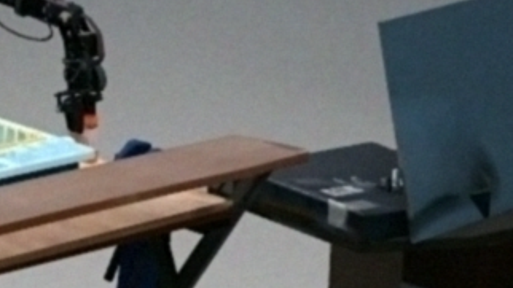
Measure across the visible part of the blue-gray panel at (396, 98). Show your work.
True span ≈ 33.4 cm
Edge pixels: (377, 24), (432, 236)
Apparent span = √((432 − 377)² + (236 − 24)²) = 219 px
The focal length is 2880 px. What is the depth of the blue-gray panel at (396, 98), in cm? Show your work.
Depth = focal length × true span ÷ apparent span = 2880 × 33.4 ÷ 219 = 439.2 cm
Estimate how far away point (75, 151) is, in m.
4.111
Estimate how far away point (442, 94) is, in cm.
438.5
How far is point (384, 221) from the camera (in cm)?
431.9
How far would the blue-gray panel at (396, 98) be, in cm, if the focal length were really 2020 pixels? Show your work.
Depth = focal length × true span ÷ apparent span = 2020 × 33.4 ÷ 219 = 308.1 cm
